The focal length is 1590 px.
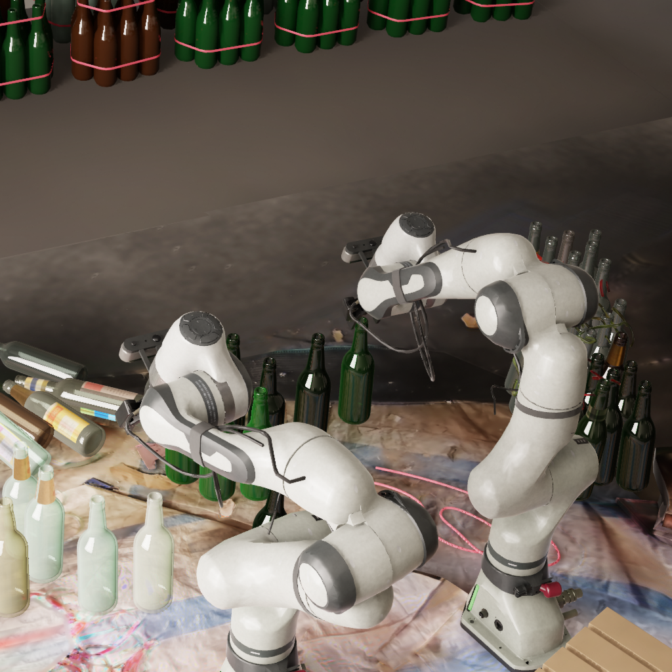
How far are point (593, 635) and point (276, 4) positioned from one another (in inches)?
108.81

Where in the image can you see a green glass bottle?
[355,369]

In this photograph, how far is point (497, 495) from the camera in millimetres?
2713

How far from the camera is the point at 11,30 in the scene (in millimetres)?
4317

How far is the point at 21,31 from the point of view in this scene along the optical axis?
439.7 centimetres

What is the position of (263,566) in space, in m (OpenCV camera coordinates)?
(-0.113, 0.358, 2.469)

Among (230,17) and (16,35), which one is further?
(230,17)

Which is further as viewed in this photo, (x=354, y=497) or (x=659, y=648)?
(x=659, y=648)

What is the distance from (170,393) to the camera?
244.0 cm

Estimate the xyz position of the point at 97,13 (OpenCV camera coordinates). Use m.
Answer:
(-0.684, -0.925, 4.557)

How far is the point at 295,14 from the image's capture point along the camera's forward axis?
4.786 metres

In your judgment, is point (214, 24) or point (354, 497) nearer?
point (354, 497)

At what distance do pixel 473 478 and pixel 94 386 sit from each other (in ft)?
3.160

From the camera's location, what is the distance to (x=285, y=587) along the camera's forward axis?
2.435 meters

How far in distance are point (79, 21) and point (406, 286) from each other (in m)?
1.965

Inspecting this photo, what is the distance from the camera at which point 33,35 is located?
4365 millimetres

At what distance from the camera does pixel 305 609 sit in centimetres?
241.1

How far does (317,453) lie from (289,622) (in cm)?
45.2
